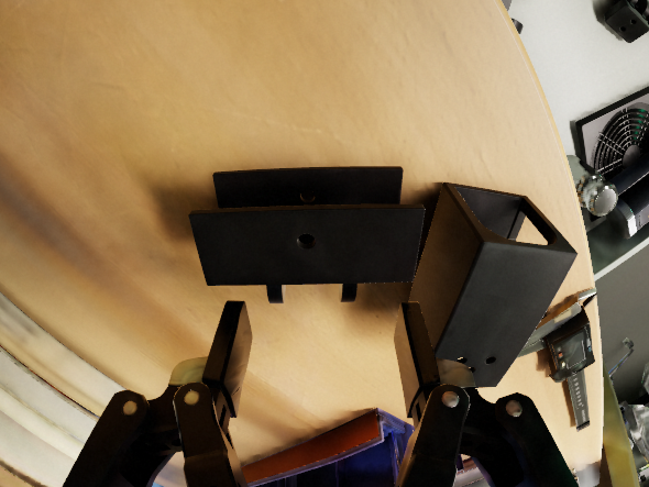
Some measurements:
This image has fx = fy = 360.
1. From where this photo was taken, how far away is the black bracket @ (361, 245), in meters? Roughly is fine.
Approximately 0.12 meters
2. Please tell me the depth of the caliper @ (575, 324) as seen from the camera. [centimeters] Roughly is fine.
Approximately 18 centimeters
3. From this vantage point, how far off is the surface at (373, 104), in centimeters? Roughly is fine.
Approximately 13 centimeters
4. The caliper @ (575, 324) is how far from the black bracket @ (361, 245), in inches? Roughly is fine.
Approximately 6 inches
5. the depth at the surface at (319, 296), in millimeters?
Approximately 179 millimeters
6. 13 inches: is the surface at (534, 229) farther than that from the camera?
No
